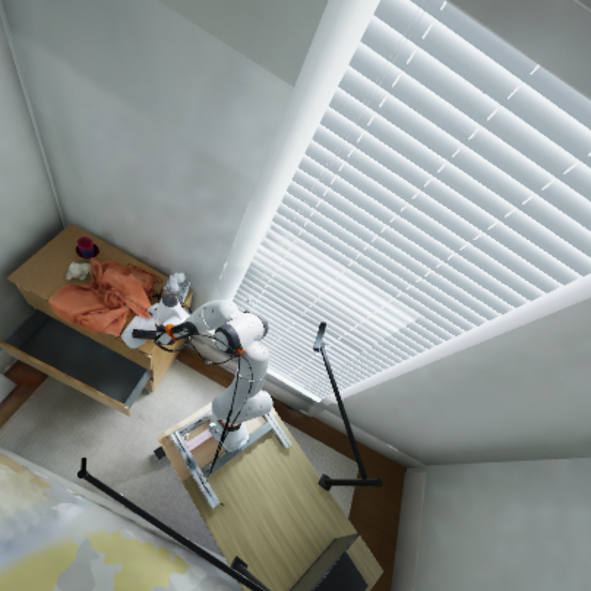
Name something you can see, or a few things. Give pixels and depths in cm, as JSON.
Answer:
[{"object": "laptop", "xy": [324, 587], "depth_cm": 112.9}, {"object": "orange cloth", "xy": [79, 307], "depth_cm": 129.1}]

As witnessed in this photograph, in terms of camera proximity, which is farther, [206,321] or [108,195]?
[108,195]

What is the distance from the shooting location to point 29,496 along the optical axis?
0.875 m

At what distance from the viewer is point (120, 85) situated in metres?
1.049

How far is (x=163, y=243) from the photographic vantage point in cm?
151.2

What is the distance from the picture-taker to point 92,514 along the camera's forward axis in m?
0.985

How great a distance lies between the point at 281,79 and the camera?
0.946m

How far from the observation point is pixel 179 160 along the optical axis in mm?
1177

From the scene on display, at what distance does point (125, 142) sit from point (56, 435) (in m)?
1.743

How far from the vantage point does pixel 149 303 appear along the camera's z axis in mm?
1458

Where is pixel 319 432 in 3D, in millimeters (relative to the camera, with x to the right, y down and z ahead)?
(156, 1216, 2370)

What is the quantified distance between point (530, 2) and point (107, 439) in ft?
7.824

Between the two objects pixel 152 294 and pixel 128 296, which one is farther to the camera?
pixel 152 294

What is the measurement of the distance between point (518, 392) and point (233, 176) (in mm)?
1618

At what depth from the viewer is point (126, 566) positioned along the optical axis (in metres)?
0.882

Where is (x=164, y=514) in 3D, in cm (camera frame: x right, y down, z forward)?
(-85.9, 143.1, 149.4)

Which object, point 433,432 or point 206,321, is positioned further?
point 433,432

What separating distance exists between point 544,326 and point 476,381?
43.1 centimetres
